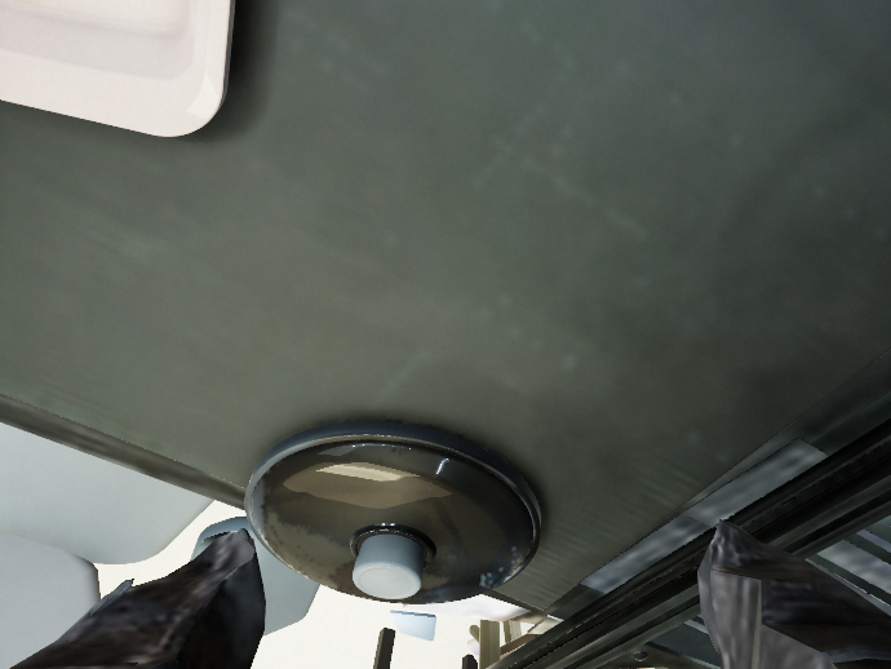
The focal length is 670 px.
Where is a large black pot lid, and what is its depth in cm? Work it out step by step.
Location: (353, 541)
Opposite edges: (246, 488), (541, 537)
Size in pixels = √((541 − 246)² + (537 − 488)²) = 299 px
Actual size ≈ 11.8 cm
Distance from the camera = focal length × actual size ÷ size in pixels = 670 × 11.8 ÷ 299 = 26.4 cm
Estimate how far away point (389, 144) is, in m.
0.170
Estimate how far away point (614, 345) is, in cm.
21.2
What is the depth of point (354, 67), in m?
0.158
